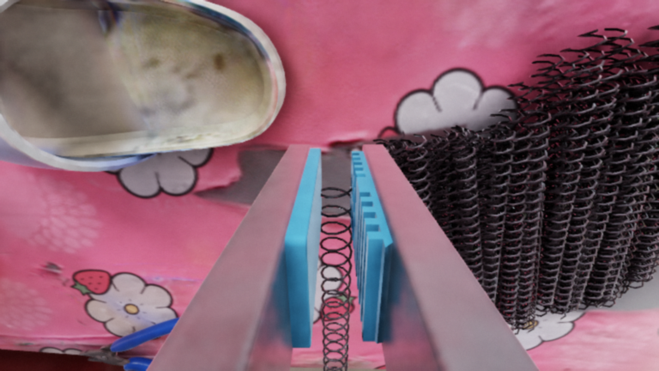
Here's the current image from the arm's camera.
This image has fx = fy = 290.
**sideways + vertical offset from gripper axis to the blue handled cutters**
Left by 16.9 cm, down by 17.8 cm

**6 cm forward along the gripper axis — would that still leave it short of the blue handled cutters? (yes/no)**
Yes

